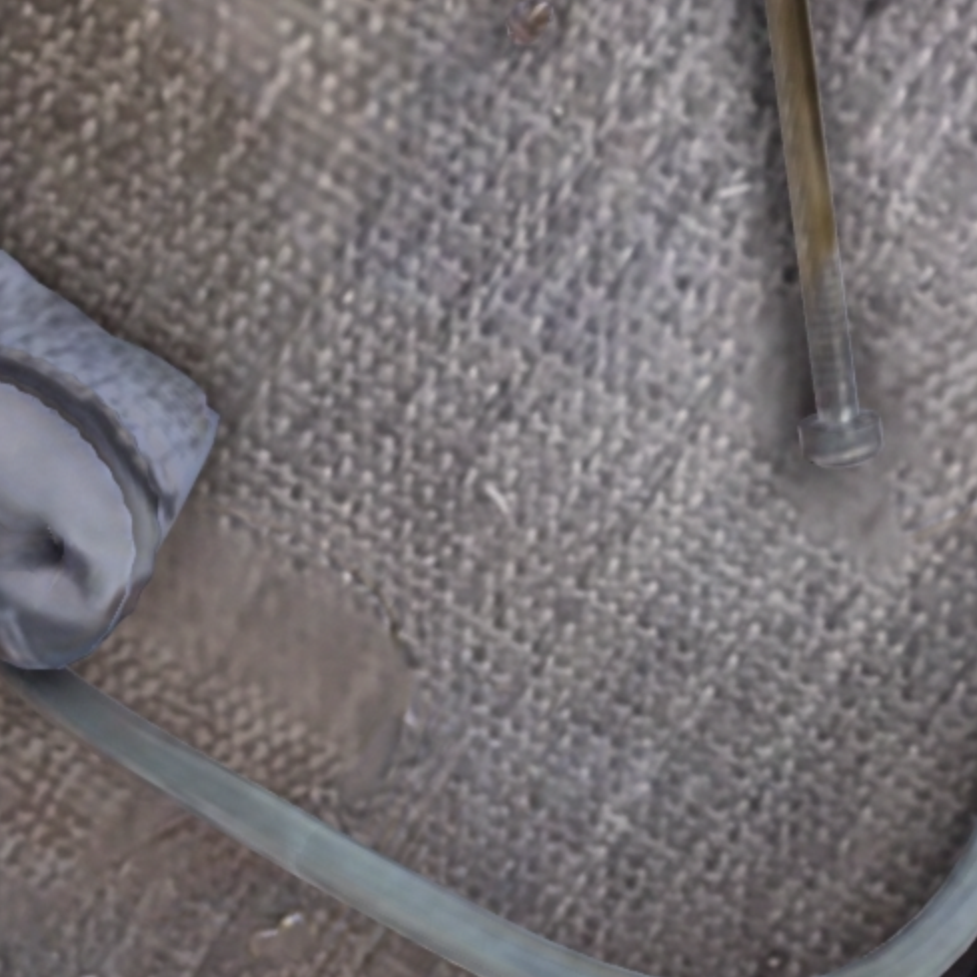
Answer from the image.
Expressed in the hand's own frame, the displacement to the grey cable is 0.027 meters left, 0.032 meters down and 0.009 meters forward.
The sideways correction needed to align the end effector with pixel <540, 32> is 0.019 meters left.
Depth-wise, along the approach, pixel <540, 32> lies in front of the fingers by 0.054 meters.
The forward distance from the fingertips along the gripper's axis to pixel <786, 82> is 0.052 meters.
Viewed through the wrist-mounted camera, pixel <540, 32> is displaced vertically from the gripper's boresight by 0.019 meters up.
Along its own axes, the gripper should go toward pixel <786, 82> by 0.002 meters right and 0.016 meters up.
